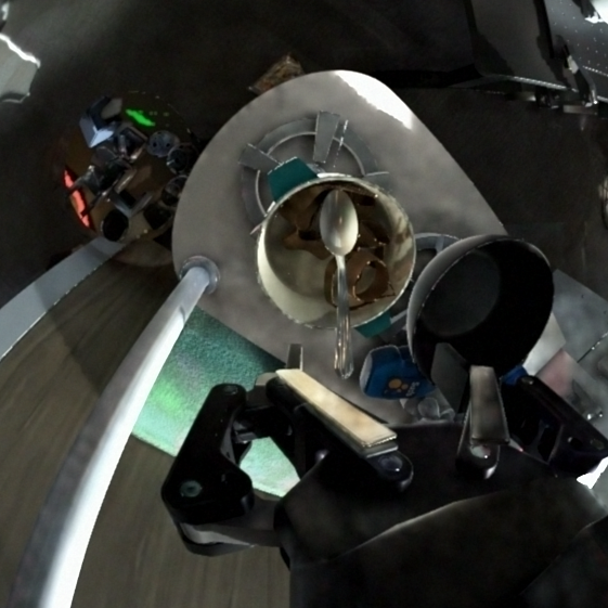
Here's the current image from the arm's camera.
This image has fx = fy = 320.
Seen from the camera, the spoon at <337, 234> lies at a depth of 248 millimetres.
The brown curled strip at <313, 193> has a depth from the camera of 236 millimetres.
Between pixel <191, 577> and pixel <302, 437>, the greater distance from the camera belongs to pixel <191, 577>.
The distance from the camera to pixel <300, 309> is 272 millimetres.
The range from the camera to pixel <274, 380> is 116 millimetres.
